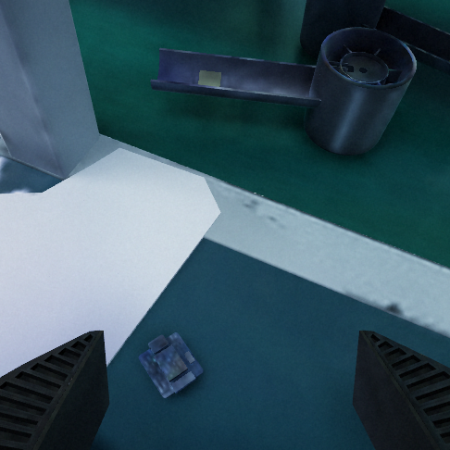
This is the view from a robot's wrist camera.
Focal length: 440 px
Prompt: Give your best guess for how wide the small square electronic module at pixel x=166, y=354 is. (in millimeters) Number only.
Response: 24

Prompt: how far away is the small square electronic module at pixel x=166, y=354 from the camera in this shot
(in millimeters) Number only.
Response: 226

